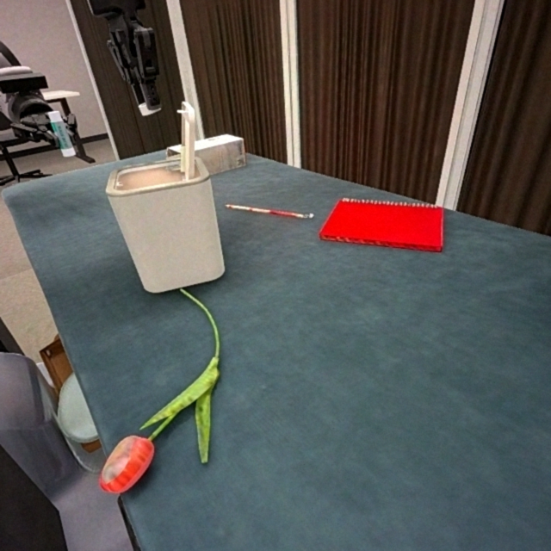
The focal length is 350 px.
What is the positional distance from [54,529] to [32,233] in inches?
22.08

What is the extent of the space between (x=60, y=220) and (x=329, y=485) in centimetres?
81.0

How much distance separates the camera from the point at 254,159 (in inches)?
44.17

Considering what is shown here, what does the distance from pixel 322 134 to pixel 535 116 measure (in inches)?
22.34

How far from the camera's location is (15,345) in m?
0.894

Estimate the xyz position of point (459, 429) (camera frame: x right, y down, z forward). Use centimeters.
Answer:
(16.7, 13.9, 32.0)

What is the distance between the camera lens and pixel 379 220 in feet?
2.176

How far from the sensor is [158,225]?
480 millimetres

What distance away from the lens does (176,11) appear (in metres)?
1.293

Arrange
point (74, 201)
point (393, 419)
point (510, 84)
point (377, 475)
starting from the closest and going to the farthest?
point (377, 475) → point (393, 419) → point (510, 84) → point (74, 201)

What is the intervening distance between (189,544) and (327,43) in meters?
1.081

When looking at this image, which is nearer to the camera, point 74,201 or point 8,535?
point 8,535

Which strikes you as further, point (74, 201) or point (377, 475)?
point (74, 201)

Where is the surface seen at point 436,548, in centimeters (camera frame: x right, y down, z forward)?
(11.3, 19.2, 24.8)

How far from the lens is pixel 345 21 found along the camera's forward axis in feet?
2.871

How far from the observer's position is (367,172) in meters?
1.005

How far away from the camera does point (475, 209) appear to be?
2.600 ft
